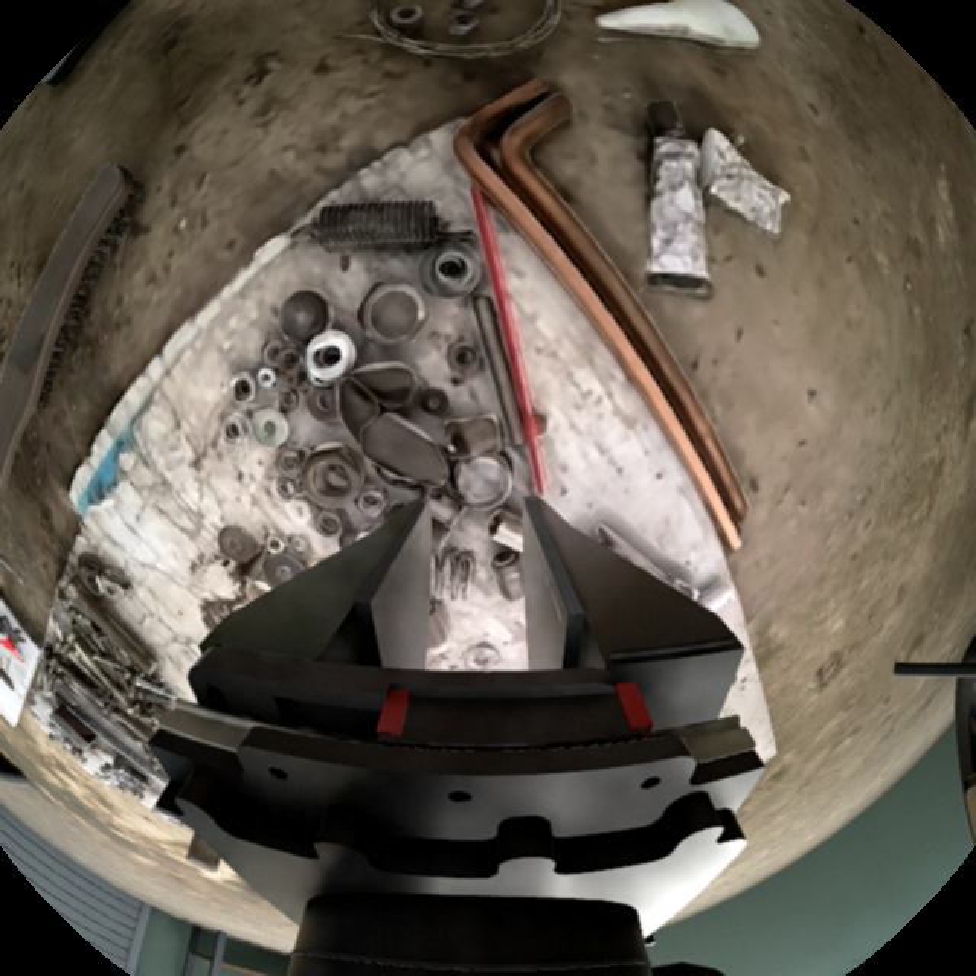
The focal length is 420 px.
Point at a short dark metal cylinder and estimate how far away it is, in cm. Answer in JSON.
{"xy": [488, 435], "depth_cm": 15.6}
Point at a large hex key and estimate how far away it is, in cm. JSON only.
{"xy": [638, 375], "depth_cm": 15.5}
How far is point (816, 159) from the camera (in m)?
0.128
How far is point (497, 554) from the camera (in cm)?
18.9
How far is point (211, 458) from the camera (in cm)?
16.3
